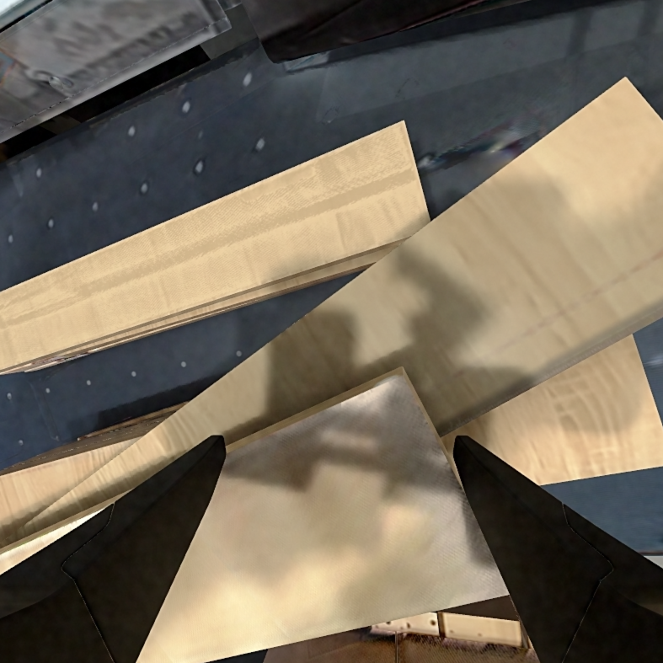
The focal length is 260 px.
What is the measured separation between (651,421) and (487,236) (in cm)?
13.2

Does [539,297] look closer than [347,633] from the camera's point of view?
Yes

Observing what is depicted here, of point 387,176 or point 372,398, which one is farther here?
point 387,176

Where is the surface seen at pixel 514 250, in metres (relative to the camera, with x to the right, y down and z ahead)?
(0.082, -0.037, 0.110)

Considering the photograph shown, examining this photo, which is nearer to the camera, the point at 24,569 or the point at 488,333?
the point at 24,569

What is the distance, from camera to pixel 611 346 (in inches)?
5.09

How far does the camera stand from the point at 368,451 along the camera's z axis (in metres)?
0.103

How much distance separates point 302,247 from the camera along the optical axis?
0.752 ft

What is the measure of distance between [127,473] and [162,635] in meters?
0.087

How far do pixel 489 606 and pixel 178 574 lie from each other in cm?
87.4

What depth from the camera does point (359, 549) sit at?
10.8cm

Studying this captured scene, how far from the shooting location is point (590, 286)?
4.12 inches

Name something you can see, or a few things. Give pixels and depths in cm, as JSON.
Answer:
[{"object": "undrilled light wood board", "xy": [232, 229], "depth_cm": 24.5}, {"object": "stack board", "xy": [325, 275], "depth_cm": 24.2}]

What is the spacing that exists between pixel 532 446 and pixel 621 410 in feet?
0.154

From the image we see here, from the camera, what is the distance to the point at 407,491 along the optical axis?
0.101 metres

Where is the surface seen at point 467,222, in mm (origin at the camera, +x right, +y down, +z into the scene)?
(63, -51, 114)

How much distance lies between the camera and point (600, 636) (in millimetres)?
48

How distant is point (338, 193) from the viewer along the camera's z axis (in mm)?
216
